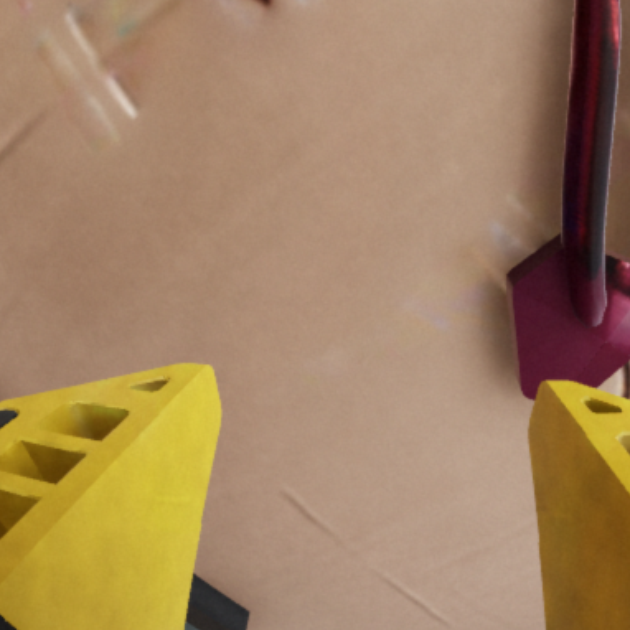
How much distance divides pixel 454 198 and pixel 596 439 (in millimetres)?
108

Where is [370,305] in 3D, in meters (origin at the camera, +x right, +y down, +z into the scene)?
(0.018, -0.003, 0.181)

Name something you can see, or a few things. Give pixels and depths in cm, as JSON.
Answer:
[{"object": "red handled pliers", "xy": [589, 337], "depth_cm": 16.4}]

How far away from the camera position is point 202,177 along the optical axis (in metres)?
0.17

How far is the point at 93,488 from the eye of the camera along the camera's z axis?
58mm

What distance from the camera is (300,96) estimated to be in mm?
153

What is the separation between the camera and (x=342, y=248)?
173mm

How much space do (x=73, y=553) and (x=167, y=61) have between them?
0.14 m

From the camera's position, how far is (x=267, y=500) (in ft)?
0.75

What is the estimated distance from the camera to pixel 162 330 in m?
0.20

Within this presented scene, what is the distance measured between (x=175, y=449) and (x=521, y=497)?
17.9 centimetres

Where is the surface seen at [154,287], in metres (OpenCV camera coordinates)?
(-0.055, -0.009, 0.188)

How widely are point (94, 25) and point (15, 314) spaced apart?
0.11m

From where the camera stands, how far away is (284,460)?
0.711 ft

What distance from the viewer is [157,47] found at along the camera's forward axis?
5.92 inches
